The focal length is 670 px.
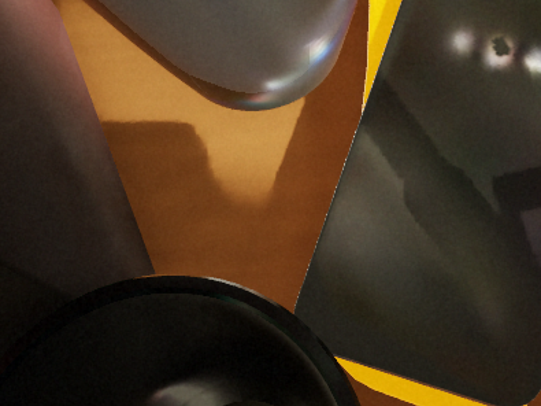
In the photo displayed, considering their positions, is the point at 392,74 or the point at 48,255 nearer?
the point at 48,255

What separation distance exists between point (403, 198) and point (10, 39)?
0.390 ft

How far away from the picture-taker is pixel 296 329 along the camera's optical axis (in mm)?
127

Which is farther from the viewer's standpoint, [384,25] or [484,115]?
[384,25]

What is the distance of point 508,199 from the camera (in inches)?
7.39

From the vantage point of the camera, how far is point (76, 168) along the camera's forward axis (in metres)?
0.198

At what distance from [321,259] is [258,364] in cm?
3.4

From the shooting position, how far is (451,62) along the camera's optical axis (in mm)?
207

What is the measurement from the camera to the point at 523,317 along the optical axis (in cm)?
17.5

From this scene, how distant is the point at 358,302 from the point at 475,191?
48 mm

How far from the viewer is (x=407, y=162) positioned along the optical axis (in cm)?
19.7

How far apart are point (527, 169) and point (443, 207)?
0.028m

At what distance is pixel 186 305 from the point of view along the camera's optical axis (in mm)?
143

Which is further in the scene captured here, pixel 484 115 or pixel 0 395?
pixel 484 115

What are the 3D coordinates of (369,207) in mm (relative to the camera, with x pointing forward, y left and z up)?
(194, -29, -1)

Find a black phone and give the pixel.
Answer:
(459,95)

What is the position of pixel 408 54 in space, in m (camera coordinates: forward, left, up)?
(0.211, -0.044, 0.047)

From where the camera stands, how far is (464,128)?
198 mm
